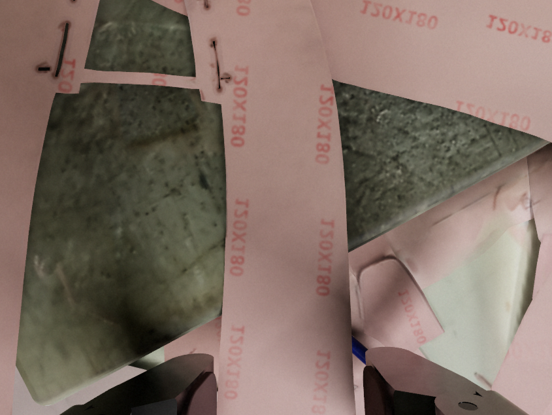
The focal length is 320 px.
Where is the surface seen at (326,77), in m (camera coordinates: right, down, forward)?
(0.022, -0.054, 0.130)

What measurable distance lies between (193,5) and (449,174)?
0.425 ft

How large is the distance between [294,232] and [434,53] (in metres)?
0.095

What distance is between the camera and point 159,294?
0.142m

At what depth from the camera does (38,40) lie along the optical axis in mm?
138

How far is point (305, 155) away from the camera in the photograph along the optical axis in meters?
0.132

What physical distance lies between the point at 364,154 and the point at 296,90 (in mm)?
40

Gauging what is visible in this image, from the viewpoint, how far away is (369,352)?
0.140 meters

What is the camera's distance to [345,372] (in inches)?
5.37

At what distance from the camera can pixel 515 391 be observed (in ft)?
0.432

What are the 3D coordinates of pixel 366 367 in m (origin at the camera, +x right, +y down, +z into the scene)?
(0.037, 0.065, 0.128)

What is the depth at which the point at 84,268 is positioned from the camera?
0.144 metres

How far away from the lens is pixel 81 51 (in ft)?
0.449

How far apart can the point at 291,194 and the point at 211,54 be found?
0.219 ft

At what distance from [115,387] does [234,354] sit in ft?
0.145

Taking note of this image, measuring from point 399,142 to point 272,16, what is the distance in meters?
0.075

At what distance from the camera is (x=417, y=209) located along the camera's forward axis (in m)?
0.135

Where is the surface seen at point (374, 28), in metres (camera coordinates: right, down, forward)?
(0.042, -0.075, 0.129)
